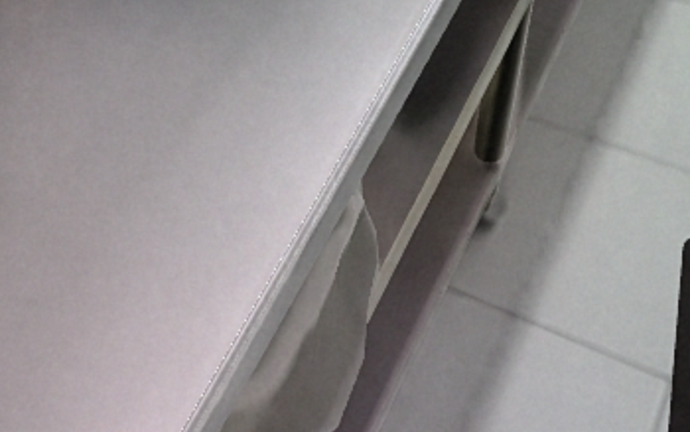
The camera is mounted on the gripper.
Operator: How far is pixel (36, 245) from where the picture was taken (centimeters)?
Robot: 50.9 centimeters
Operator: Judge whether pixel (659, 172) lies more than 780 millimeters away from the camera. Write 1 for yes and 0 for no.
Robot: 1
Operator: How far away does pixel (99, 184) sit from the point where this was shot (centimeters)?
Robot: 52.6 centimeters
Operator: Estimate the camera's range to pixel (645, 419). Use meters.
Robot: 1.346 meters
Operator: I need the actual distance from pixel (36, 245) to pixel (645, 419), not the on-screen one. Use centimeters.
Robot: 100.5 centimeters
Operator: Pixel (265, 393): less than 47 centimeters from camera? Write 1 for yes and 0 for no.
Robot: 0
